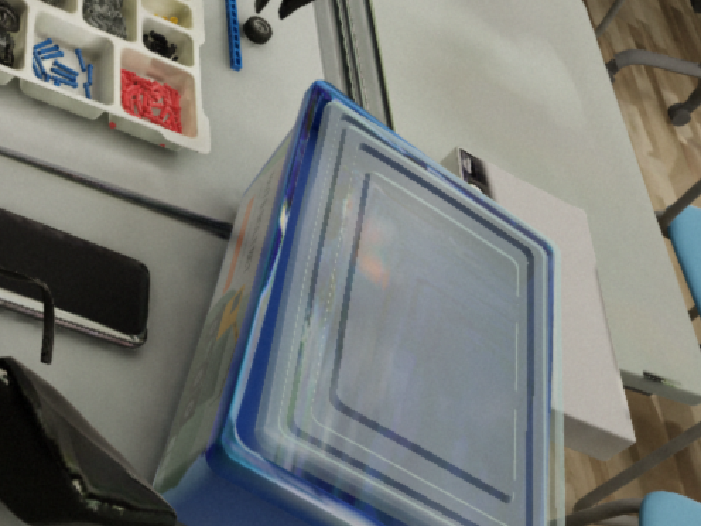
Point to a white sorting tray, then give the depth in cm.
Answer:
[34,13], 119.1 cm

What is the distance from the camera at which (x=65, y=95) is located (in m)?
1.159

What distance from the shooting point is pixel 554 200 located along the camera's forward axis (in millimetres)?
1535

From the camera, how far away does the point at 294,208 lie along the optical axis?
1139 millimetres

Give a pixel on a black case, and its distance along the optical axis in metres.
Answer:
(28, 436), 0.886 metres

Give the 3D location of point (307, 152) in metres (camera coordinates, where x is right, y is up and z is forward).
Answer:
(-0.038, 0.098, 1.192)

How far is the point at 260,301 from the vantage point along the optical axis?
0.998 meters

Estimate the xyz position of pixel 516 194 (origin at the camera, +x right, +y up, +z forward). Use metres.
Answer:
(0.183, 0.076, 1.491)

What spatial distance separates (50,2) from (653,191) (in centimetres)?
219.5

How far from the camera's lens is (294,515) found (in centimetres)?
93.1

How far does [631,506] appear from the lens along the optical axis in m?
1.879

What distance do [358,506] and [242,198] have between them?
0.353 m

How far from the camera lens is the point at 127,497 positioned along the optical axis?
0.887m

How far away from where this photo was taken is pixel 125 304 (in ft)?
3.590
